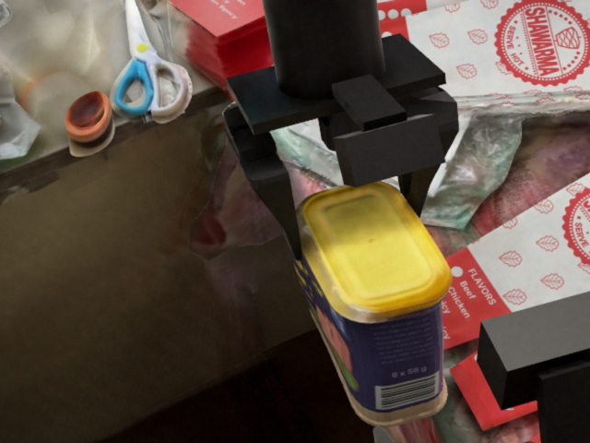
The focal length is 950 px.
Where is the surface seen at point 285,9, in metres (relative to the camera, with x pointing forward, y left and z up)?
(0.457, 0.005, 0.102)

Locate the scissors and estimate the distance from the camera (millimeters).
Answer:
(152, 67), 791 millimeters

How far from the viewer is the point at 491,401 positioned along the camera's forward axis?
630 mm

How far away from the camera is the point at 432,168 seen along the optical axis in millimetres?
518

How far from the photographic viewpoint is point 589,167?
73.4 cm

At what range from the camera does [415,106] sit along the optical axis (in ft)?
1.607

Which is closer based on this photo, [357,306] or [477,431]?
[357,306]

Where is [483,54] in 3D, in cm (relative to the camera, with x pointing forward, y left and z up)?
(74.3, -14.8, 13.0)

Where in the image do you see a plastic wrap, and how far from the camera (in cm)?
(488, 134), 73.5 cm

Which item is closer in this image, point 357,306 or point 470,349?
point 357,306

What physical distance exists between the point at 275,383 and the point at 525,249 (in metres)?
0.786

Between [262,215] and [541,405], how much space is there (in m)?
0.594

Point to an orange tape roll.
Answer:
[94, 120]

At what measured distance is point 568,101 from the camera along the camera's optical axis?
0.729 metres

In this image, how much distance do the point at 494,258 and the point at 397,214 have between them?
0.175 metres

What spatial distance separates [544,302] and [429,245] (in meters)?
0.189

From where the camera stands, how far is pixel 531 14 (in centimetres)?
75.2

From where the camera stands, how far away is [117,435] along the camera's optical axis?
1.383 metres

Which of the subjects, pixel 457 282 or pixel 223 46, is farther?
pixel 223 46

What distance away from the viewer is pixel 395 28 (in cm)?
75.2
